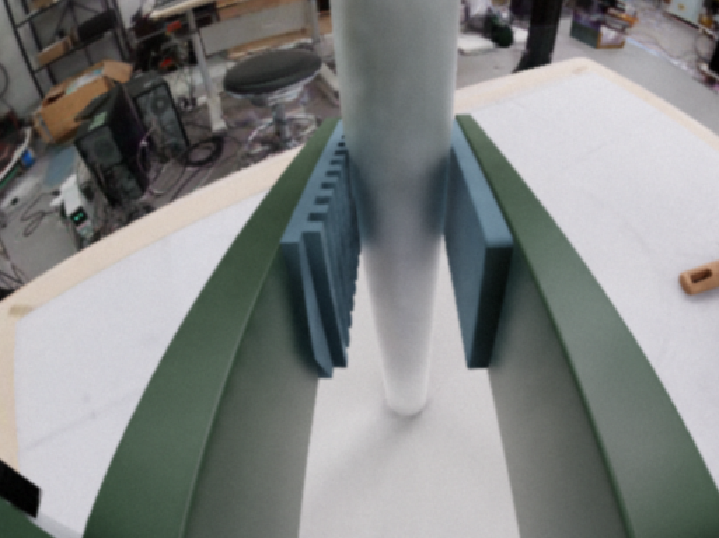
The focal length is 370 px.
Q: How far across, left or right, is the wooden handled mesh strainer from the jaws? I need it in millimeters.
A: 247 mm right
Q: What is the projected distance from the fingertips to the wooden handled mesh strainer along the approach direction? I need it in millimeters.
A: 89 mm
